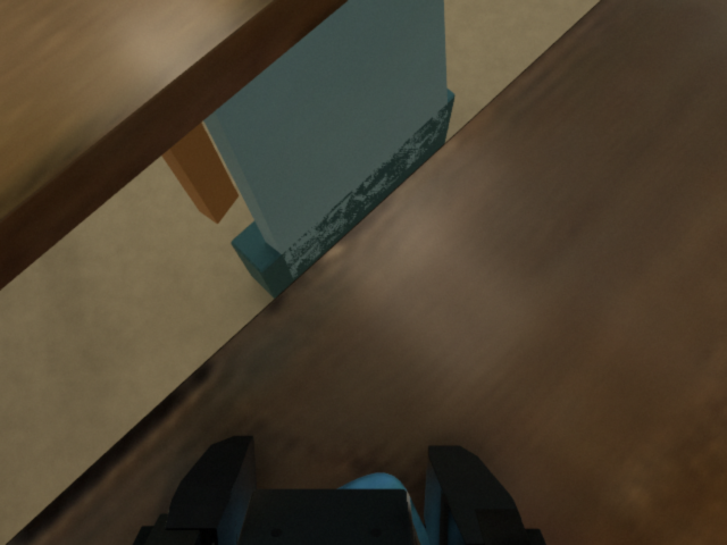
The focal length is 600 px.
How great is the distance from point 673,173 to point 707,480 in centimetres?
10.5

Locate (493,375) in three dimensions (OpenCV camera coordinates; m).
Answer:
(0.042, 0.033, 0.194)

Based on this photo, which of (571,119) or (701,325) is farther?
(571,119)

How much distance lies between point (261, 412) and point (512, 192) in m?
0.116

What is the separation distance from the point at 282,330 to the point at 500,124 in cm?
11.1

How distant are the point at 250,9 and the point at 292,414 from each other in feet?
0.399

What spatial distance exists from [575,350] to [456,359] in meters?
0.039

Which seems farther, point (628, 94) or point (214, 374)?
point (628, 94)

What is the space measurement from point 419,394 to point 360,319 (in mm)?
31

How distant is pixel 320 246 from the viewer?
92.2 centimetres

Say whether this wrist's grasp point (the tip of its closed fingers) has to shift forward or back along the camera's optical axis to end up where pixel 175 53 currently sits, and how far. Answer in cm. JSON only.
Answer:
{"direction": "back", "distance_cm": 6.3}

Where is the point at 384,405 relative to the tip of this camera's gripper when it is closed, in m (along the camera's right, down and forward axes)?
(0.014, -0.017, 0.013)

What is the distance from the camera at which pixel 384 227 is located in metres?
0.211

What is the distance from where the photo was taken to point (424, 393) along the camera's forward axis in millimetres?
193

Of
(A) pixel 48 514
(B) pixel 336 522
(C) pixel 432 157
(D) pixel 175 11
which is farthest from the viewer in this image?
(C) pixel 432 157

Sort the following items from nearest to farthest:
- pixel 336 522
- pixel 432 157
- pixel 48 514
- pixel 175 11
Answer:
1. pixel 336 522
2. pixel 175 11
3. pixel 48 514
4. pixel 432 157

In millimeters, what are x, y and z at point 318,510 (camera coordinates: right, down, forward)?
(-8, 41, 102)

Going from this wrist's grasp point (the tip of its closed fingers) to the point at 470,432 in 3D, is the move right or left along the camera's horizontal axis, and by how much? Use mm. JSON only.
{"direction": "right", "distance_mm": 41}

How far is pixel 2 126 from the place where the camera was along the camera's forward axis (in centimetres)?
11.1

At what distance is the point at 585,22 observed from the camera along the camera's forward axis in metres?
0.237

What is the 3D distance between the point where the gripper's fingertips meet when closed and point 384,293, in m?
0.059

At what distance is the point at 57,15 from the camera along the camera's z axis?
4.70 inches

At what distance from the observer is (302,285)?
0.205 meters

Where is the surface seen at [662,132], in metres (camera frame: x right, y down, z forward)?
(0.111, -0.052, 0.221)

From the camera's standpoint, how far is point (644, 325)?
0.199 m

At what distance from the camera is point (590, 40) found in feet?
0.769

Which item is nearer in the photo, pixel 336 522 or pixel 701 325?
pixel 336 522
